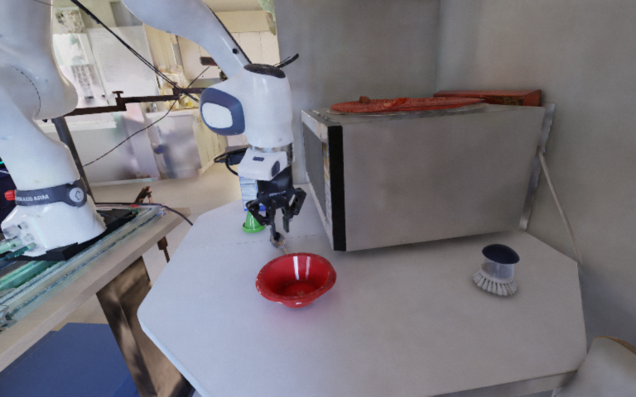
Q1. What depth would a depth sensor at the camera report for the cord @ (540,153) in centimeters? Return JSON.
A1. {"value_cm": 62.9}

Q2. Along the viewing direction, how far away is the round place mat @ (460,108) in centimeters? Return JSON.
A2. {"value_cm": 58.1}

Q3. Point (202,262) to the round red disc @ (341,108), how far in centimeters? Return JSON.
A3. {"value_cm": 51.5}

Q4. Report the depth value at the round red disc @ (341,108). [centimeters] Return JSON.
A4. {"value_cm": 72.4}

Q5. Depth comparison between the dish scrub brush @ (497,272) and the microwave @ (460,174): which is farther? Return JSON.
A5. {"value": "microwave"}

